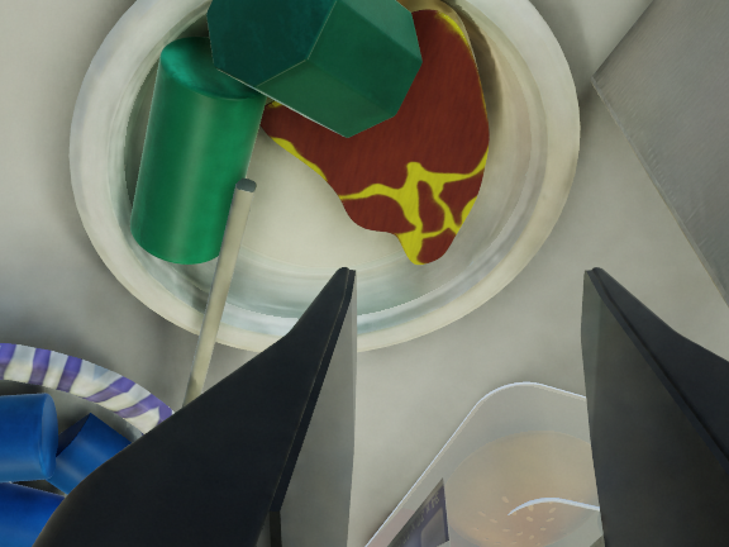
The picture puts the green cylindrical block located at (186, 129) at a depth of 10 inches.
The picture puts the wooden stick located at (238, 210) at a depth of 11 inches.
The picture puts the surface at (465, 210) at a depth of 12 inches.
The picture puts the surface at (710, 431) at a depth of 4 inches.
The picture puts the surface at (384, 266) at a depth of 13 inches.
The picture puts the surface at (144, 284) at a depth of 12 inches.
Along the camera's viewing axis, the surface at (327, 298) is 6 inches out.
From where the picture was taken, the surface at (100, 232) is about 12 inches away.
